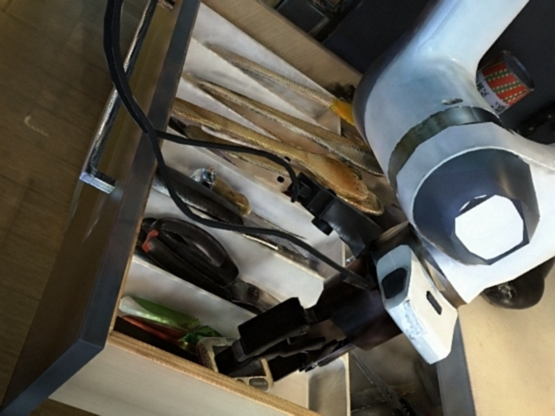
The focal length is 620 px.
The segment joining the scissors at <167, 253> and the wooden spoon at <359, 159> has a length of 15in.
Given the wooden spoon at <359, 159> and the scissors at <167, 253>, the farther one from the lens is the wooden spoon.
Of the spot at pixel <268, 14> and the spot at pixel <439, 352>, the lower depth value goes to the spot at pixel <439, 352>.
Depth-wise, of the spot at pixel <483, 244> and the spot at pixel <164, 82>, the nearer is the spot at pixel <483, 244>.
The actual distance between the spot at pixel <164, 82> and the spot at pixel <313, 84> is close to 16in.
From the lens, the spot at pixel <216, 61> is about 33in away.
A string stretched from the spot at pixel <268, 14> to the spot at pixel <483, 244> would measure 24in.
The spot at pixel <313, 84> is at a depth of 38in.
